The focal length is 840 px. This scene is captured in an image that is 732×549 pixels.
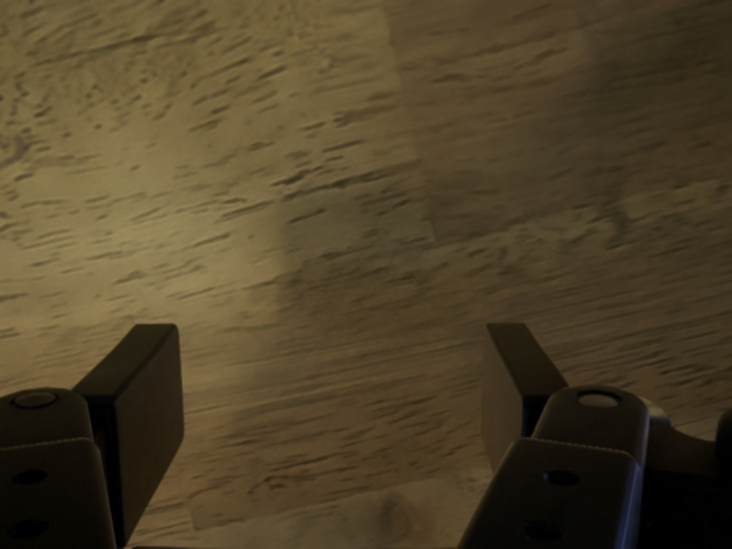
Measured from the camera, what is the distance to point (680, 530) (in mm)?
96

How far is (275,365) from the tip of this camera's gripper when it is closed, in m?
0.079

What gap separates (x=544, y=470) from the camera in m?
0.072

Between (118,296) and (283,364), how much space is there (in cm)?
4.7

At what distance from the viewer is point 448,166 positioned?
216 mm

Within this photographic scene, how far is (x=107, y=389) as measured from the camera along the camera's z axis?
110 millimetres

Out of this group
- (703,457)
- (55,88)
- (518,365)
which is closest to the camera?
(703,457)

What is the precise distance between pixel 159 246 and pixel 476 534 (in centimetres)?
17.1

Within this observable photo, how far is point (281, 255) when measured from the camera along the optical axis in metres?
0.220

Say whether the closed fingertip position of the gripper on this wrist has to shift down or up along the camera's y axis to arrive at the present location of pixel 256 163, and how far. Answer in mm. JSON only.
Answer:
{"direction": "up", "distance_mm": 46}

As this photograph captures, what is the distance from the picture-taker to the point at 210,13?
0.208m

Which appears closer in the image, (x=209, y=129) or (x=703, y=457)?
(x=703, y=457)

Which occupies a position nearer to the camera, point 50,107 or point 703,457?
point 703,457

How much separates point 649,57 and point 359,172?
0.078 meters

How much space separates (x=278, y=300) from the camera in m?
0.223

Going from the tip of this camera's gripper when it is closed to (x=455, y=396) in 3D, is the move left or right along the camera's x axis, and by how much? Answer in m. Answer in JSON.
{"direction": "right", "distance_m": 0.030}

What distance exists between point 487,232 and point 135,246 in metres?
0.091

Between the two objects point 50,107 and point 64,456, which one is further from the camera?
point 50,107

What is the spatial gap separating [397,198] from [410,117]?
0.068 feet

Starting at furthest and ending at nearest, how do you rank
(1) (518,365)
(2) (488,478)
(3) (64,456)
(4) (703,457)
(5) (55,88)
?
(2) (488,478), (5) (55,88), (1) (518,365), (4) (703,457), (3) (64,456)

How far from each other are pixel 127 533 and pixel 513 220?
0.447 feet

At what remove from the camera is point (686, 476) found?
0.093 metres

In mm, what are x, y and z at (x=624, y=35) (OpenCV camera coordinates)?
(65, -60, 211)

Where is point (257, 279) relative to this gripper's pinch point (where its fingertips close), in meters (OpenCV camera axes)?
(-0.023, -0.017, 0.073)

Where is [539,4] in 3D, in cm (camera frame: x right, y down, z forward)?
(4.3, -6.7, 20.9)

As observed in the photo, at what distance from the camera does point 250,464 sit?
0.231 m

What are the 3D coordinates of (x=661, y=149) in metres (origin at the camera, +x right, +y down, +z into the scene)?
(0.076, -0.032, 0.216)
